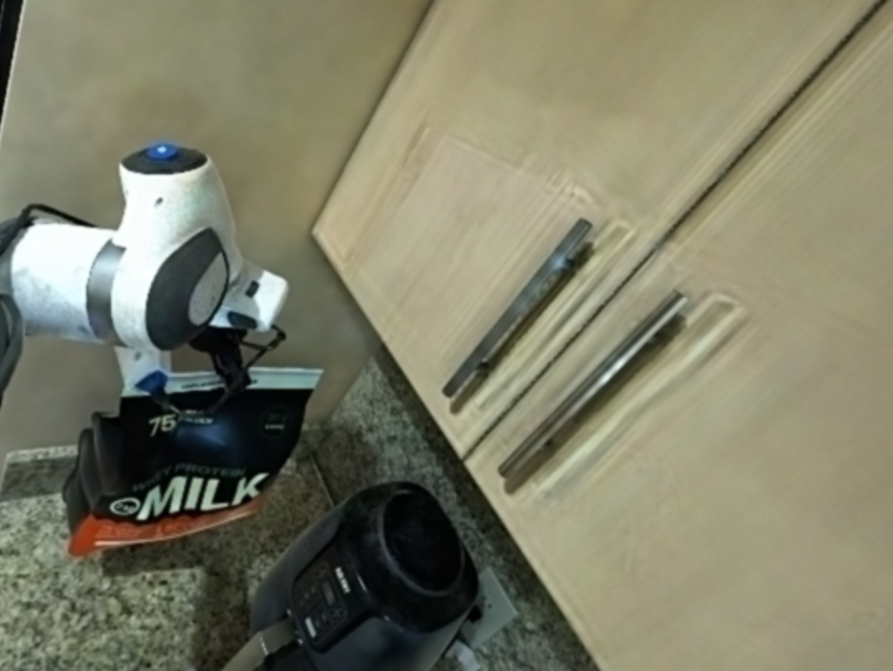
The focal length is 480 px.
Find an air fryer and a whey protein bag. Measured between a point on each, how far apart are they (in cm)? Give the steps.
Air fryer: at (392, 543), depth ≈ 67.4 cm
Whey protein bag: at (181, 465), depth ≈ 67.3 cm
Gap in the image plane ≈ 31.6 cm
Depth gap = 67.4 - 67.3 = 0.1 cm
Total distance = √(gap in the image plane² + depth gap²) = √(31.6² + 0.1²) = 31.6 cm
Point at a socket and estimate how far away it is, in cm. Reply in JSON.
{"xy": [498, 613], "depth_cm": 75.0}
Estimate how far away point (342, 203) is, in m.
0.678
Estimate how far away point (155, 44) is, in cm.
47.8
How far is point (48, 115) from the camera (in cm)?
47.4
